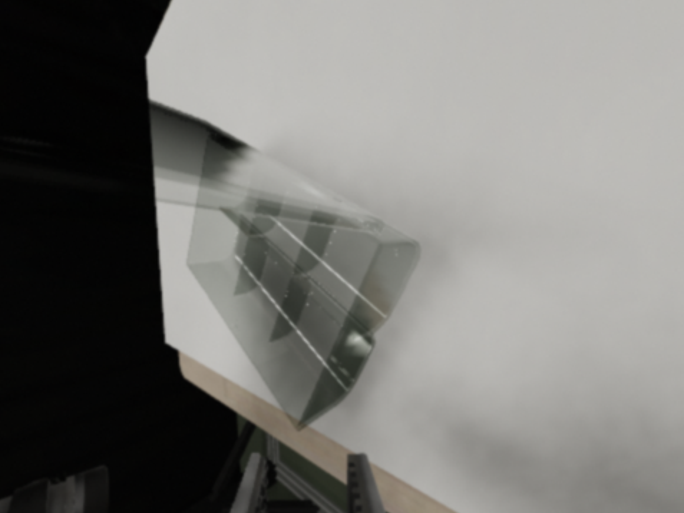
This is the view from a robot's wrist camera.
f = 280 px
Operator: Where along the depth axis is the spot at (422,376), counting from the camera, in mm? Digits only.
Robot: 162
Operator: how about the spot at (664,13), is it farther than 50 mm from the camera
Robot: yep
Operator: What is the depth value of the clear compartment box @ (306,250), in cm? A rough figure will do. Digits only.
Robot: 18
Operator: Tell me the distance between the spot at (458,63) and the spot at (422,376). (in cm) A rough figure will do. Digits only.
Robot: 16
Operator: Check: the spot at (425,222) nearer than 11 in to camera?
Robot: yep
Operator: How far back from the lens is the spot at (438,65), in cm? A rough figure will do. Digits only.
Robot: 14
